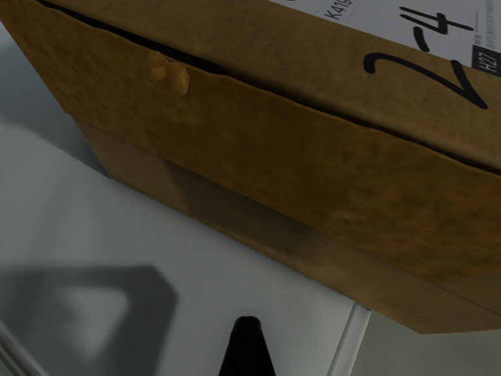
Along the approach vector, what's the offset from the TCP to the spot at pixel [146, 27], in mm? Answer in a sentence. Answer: The spot at pixel [146, 27] lies ahead of the gripper tips, along the gripper axis, by 11 mm.
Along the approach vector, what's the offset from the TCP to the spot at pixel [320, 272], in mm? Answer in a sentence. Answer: The spot at pixel [320, 272] lies ahead of the gripper tips, along the gripper axis, by 30 mm.
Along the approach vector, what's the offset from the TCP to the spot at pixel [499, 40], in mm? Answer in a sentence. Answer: The spot at pixel [499, 40] lies ahead of the gripper tips, along the gripper axis, by 24 mm.
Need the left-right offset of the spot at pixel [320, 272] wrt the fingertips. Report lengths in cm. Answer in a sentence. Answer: The left/right displacement of the spot at pixel [320, 272] relative to the tool tip is 3.5 cm to the right.
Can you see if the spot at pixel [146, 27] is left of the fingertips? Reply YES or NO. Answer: YES
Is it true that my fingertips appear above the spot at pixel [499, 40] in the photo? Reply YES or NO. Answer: NO.
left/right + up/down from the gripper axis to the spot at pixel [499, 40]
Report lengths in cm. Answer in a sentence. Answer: Move the gripper 7.4 cm to the right and 9.4 cm up.
